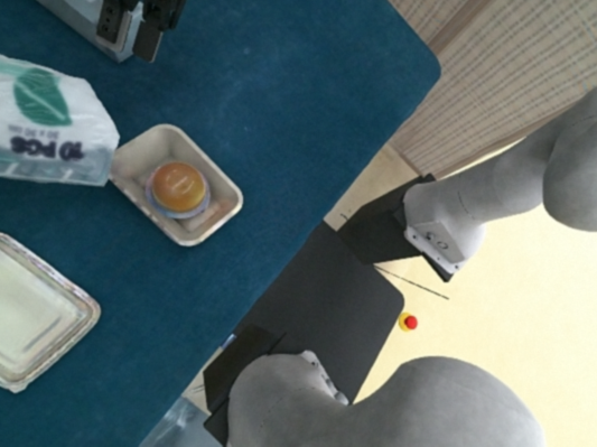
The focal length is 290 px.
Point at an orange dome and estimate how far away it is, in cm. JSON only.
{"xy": [178, 182], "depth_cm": 40.3}
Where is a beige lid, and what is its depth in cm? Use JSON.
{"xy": [49, 307], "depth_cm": 37.7}
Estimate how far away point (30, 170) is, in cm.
27.6
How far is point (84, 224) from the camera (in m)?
0.417
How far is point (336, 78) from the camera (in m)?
0.669
